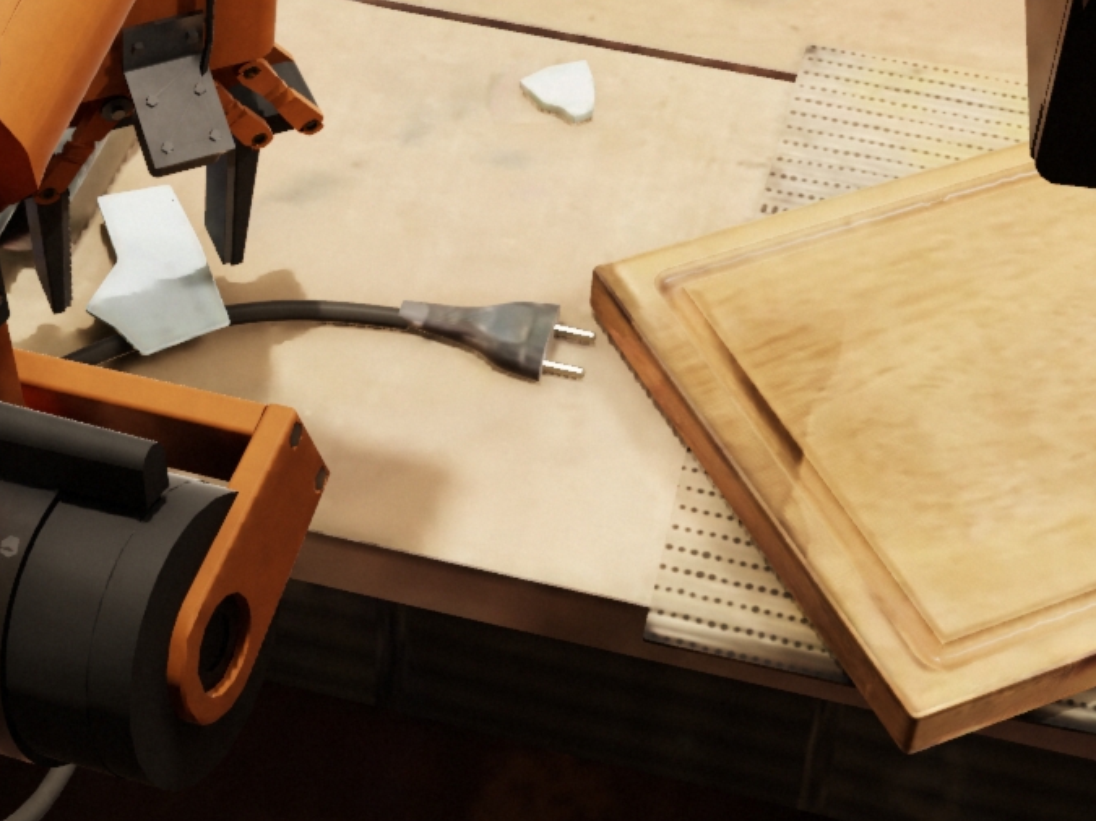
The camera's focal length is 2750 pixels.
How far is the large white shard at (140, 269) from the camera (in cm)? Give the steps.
Actual span ≈ 4.0 cm
Edges: (100, 284), (201, 247)
Span in the image = √((201 - 100)² + (284 - 247)²) = 108 px
Distance from the camera = focal length · actual span / span in the image = 2750 · 4.0 / 108 = 101.9 cm
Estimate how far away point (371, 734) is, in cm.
193.5
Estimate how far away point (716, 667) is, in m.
0.920
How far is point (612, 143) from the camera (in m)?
1.085
